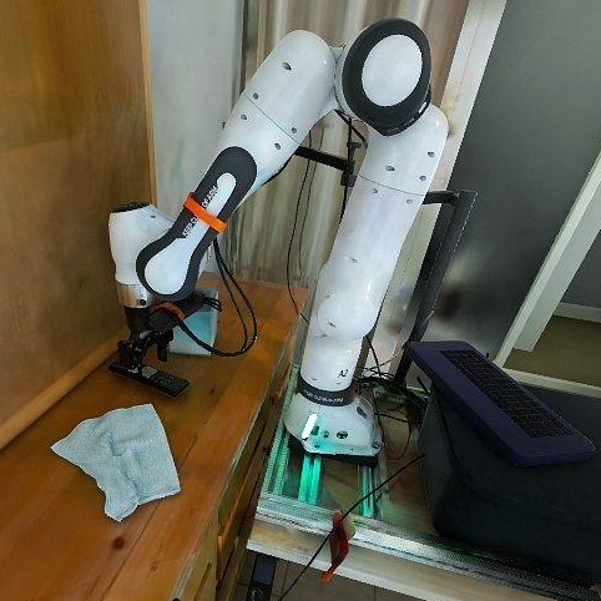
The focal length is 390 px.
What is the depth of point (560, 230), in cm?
158.2
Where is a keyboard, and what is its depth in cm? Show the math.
Pixel: (493, 410)
Edges: (414, 341), (563, 462)
Span in pixels = √((563 - 414)² + (462 - 341)²) = 192 px
Physical span ≈ 37.3 cm
Distance = focal length · physical span / span in pixels = 390 · 37.3 / 192 = 75.8 cm
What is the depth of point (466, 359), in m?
0.89
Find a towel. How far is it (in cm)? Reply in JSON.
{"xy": [106, 451], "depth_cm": 67.7}
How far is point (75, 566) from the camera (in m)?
0.53
